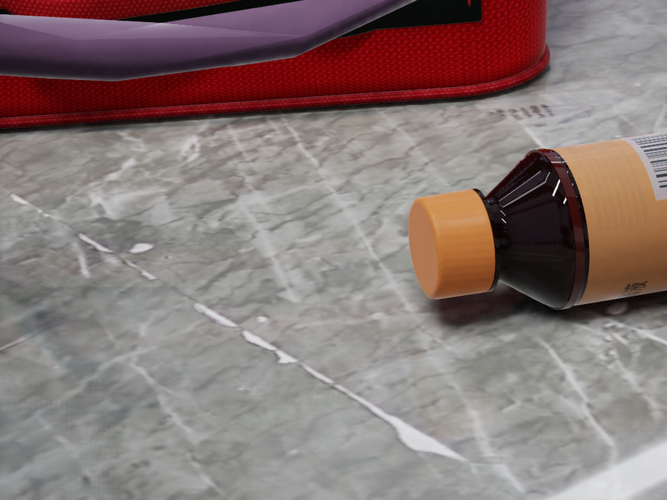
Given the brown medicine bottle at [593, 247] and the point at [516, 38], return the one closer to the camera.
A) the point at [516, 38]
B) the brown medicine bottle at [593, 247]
B)
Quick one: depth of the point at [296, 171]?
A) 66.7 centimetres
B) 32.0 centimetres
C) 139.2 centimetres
A)
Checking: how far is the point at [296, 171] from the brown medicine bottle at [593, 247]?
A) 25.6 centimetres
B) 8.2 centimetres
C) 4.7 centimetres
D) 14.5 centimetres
D)
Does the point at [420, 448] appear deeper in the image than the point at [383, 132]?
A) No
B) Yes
A)
